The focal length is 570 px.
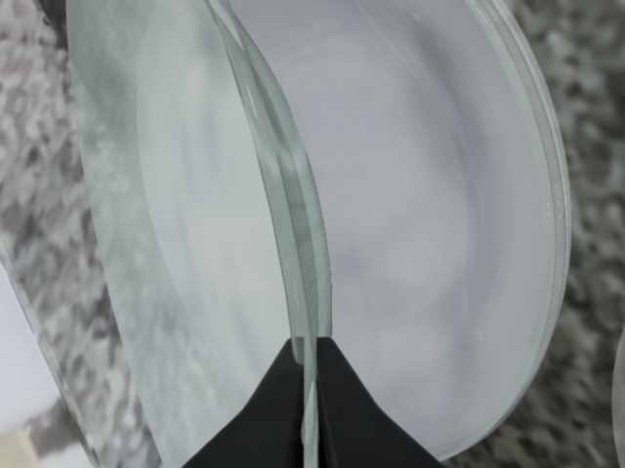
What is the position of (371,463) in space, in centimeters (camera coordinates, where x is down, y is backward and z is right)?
(2.6, -6.5, 0.7)

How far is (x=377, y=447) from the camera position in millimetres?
69

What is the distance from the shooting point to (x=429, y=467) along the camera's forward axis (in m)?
0.064

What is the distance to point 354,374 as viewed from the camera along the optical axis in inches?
3.62

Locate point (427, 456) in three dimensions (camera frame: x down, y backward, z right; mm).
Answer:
(26, -66, 13)

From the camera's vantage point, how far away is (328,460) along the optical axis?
79 millimetres

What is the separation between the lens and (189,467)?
0.210ft

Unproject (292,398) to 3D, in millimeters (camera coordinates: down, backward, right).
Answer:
(24, -83, -3)

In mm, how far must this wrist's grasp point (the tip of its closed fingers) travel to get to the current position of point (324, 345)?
12

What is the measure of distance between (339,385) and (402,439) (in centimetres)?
1.8

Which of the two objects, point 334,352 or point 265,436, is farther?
point 334,352

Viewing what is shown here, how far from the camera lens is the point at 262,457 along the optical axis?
6.6cm

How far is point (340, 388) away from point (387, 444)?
0.058ft

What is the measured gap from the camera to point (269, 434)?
0.235 feet

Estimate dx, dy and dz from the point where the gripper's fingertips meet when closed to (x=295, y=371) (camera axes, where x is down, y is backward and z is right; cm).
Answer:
(-0.3, 2.4, -0.2)

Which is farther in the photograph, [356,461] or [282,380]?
[282,380]

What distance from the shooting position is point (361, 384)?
8.8 cm

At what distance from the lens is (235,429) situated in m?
0.073
